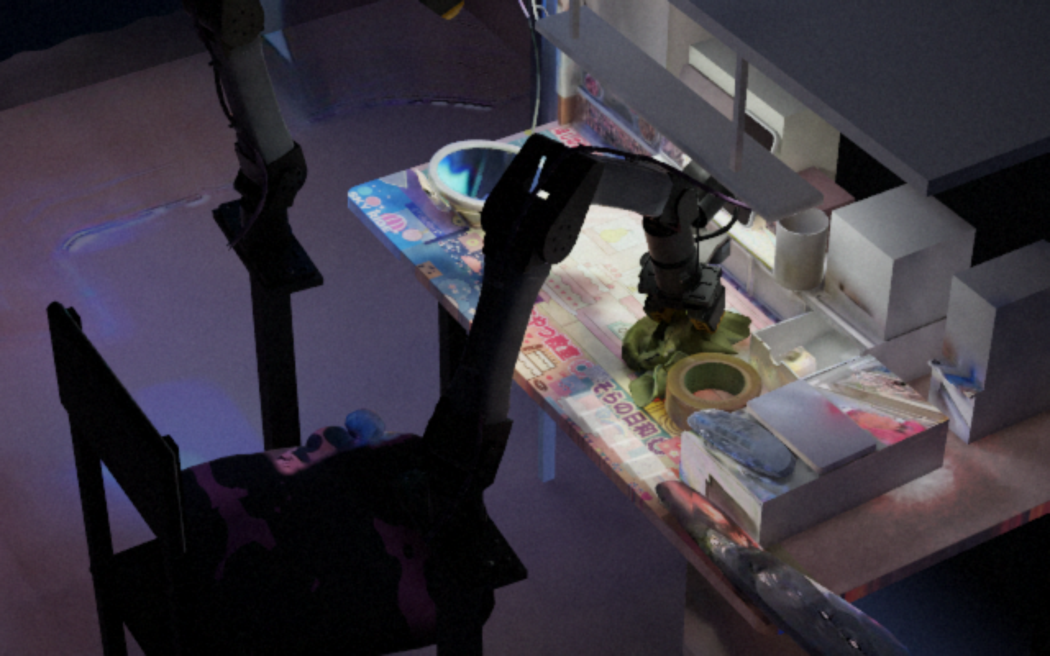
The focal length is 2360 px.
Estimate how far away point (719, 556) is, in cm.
264.0
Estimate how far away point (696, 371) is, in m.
2.891
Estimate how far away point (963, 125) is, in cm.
243.6
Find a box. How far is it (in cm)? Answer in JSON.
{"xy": [816, 428], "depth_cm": 272.3}
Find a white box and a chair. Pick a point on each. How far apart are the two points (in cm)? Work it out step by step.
White box: at (880, 251), depth ≈ 281.1 cm
Chair: at (151, 571), depth ≈ 308.5 cm
Difference in the image plane ≈ 100.1 cm
Depth difference = 308.5 - 281.1 = 27.4 cm
Straight-line distance = √(difference in the image plane² + depth difference²) = √(100.1² + 27.4²) = 103.8 cm
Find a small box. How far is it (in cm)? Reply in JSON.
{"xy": [857, 386], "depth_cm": 280.2}
